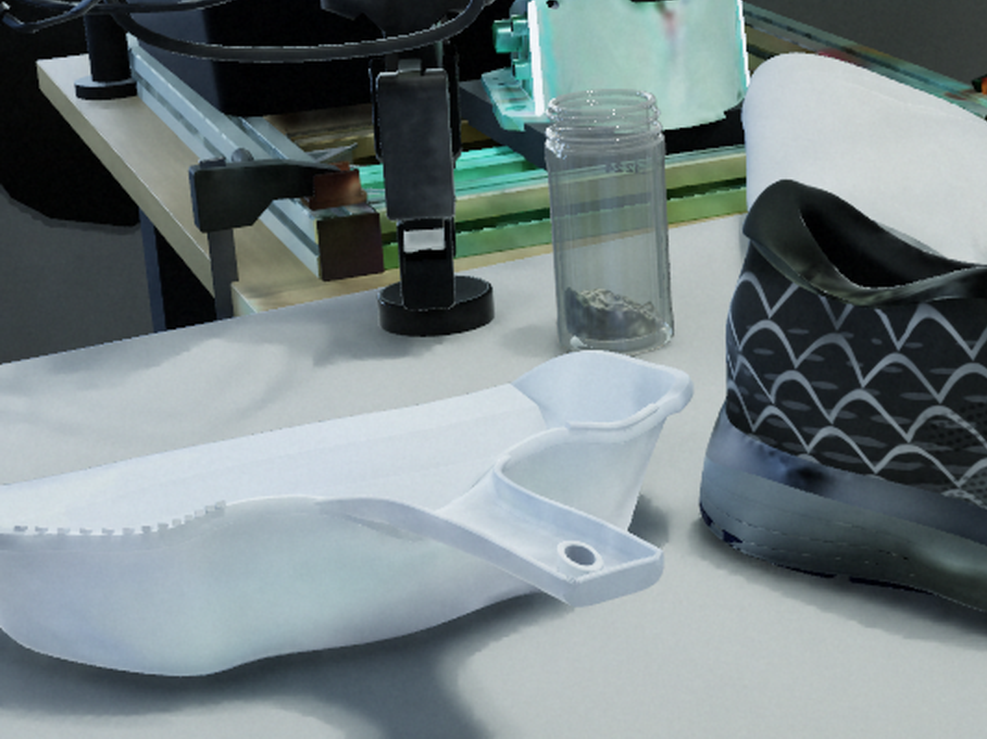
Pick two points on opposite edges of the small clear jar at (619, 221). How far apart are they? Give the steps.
Actual span ≈ 4.6 cm
Opposite edges: (552, 225), (666, 219)
Span in the image = √((666 − 552)² + (225 − 219)²) = 114 px
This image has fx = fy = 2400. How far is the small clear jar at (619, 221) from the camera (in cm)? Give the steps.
Depth = focal length × actual span / span in the image = 2400 × 4.6 / 114 = 96.8 cm
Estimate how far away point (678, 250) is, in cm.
110.9
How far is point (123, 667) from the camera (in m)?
0.697
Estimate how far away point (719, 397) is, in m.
0.909
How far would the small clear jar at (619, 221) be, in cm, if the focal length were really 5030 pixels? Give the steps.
Depth = focal length × actual span / span in the image = 5030 × 4.6 / 114 = 203.0 cm
